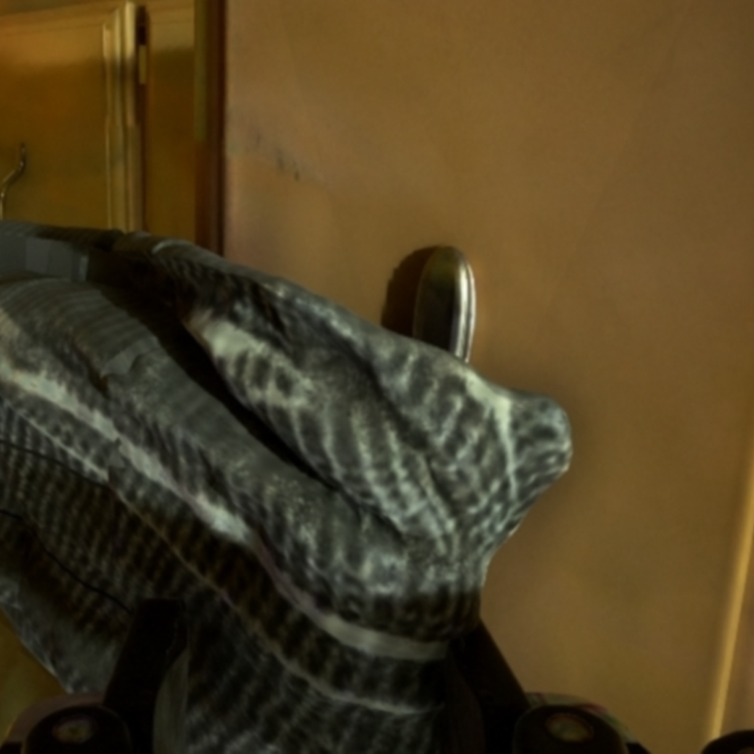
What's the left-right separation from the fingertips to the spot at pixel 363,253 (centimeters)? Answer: The sideways correction needed to align the end effector with the spot at pixel 363,253 is 1.1 cm to the right.
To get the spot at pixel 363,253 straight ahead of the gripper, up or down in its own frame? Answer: To aim directly at the spot at pixel 363,253, the end effector must shift, in its own frame, up.
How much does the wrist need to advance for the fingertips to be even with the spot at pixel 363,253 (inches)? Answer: For the fingertips to be even with the spot at pixel 363,253, the arm must advance 0.6 in.
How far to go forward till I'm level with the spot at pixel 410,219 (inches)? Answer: In the pointing direction, the distance still to close between the jaws and the spot at pixel 410,219 is 0.3 in.
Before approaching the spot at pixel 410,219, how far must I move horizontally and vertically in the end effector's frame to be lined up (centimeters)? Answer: The in-plane displacement from the gripper axis to the spot at pixel 410,219 amounts to 1.9 cm to the right and 7.5 cm up.
